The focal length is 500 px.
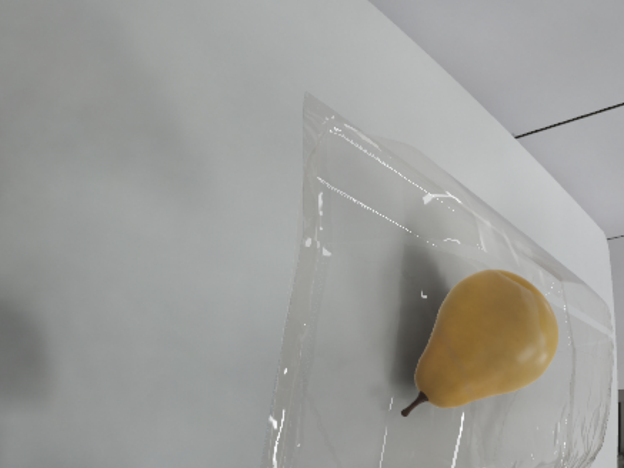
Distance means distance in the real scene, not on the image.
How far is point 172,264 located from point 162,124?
5.4 centimetres

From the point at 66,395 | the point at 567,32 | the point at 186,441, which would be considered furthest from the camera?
the point at 567,32

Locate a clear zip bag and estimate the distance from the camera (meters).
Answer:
[447, 400], 0.157 meters

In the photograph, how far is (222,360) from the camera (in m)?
0.192

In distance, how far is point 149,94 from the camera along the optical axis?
18.6cm

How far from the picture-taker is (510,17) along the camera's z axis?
1.018ft

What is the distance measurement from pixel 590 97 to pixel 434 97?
6.28 inches

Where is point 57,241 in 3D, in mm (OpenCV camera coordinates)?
(-84, 4, 153)

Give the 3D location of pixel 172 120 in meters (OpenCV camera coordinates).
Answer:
(-0.056, -0.044, 0.192)

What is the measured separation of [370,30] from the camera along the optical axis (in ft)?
1.002

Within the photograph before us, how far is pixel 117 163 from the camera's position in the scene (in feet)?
0.568

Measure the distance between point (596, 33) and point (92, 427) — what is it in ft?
1.263

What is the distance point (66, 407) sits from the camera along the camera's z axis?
0.145m

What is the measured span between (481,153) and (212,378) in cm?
29.8

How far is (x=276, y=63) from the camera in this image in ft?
0.784

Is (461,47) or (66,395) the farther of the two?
(461,47)

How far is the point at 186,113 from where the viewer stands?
0.198m

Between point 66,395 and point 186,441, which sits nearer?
point 66,395
